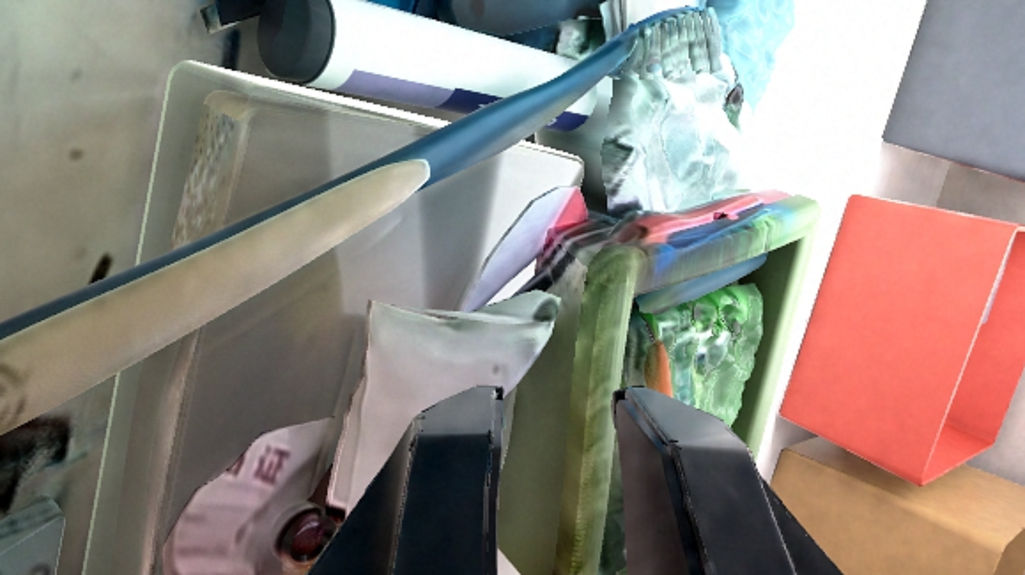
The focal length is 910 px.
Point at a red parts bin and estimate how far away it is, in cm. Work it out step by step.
Location: (875, 354)
Opposite edges: (878, 466), (962, 212)
Size in pixels = sqrt((962 - 878)^2 + (466 - 212)^2) = 268 px
True size ≈ 12.0 cm
Depth = focal length * true size / size in pixels = 910 * 12.0 / 268 = 40.7 cm
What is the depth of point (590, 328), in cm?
20.2
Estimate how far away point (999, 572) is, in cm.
50.6
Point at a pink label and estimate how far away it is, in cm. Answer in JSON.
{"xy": [282, 475], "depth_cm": 18.6}
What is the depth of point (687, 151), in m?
0.247
